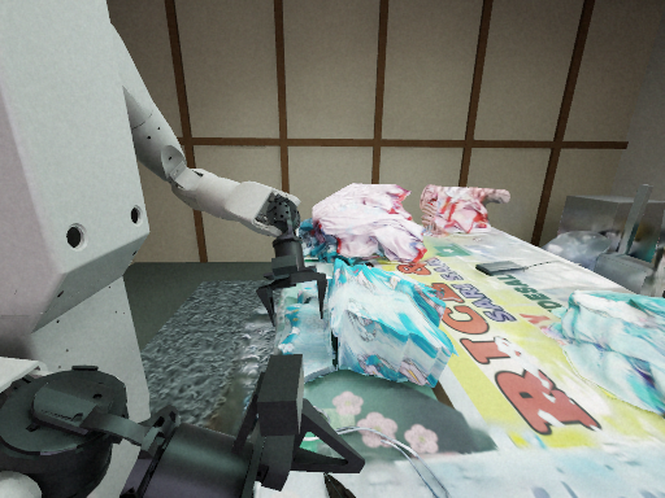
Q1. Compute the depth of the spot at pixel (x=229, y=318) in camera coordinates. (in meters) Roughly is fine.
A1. 2.17 metres.

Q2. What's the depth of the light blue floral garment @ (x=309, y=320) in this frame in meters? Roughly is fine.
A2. Looks like 0.63 metres.

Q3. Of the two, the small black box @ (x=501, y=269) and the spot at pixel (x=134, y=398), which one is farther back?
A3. I'd go with the small black box @ (x=501, y=269).

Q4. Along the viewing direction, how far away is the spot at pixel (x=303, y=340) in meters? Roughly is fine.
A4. Somewhere near 0.57 metres.

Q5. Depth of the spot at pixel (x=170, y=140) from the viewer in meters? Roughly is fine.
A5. Depth: 0.73 metres.

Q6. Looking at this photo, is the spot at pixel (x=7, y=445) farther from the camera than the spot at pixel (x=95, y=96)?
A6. No

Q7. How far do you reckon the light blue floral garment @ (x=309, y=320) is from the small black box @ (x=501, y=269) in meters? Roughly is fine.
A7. Roughly 0.65 metres.

